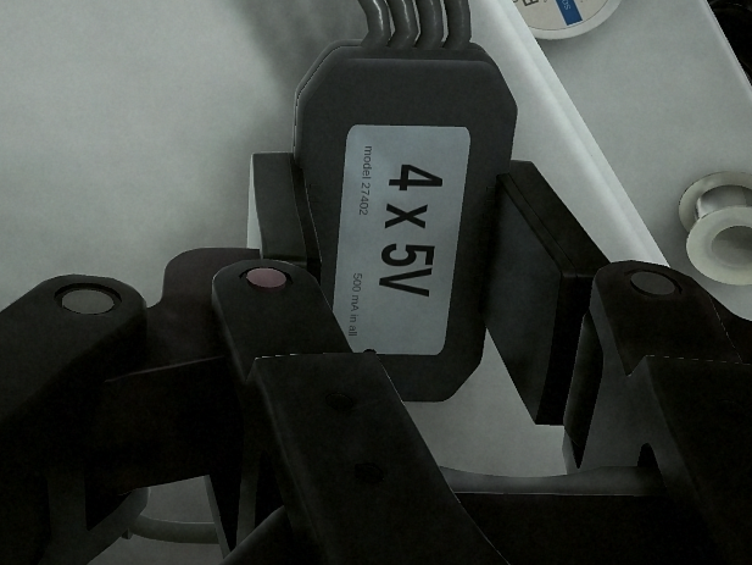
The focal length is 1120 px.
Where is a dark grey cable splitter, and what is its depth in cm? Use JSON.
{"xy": [395, 186], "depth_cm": 15.5}
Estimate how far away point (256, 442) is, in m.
0.098
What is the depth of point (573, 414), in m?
0.127
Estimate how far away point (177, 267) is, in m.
0.131
